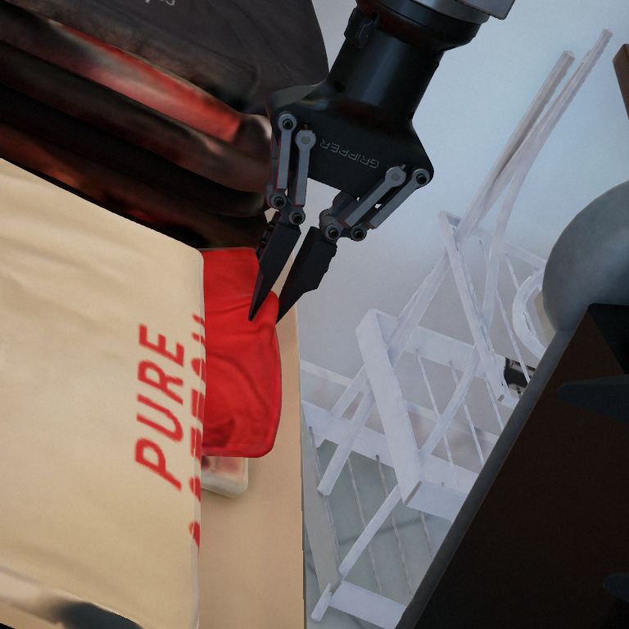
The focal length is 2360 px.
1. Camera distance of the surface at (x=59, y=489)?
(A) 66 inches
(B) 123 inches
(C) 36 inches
C
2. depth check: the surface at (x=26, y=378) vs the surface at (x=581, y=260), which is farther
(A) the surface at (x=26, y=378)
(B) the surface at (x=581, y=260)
B
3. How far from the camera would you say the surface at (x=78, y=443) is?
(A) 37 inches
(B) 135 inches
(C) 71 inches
A
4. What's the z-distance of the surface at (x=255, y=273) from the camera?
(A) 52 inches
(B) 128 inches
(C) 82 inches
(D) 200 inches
A
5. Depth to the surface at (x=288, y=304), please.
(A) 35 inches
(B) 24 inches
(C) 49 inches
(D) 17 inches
C
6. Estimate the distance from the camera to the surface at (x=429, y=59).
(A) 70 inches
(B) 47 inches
B
